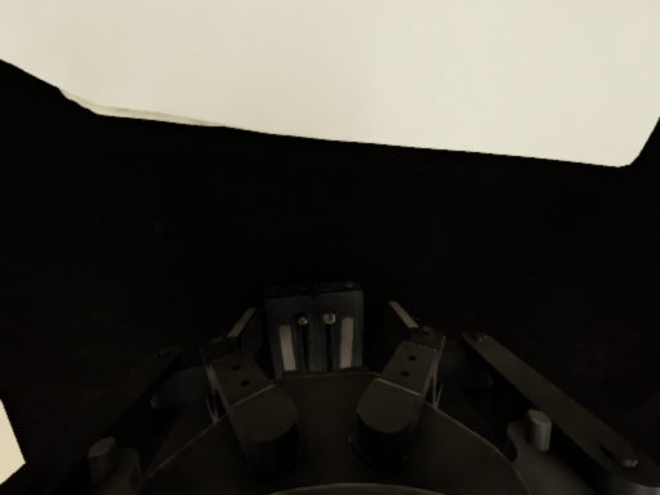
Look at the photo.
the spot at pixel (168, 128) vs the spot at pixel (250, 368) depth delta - 4 centimetres
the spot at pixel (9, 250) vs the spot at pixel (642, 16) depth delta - 2 centimetres
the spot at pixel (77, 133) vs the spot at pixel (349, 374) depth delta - 3 centimetres
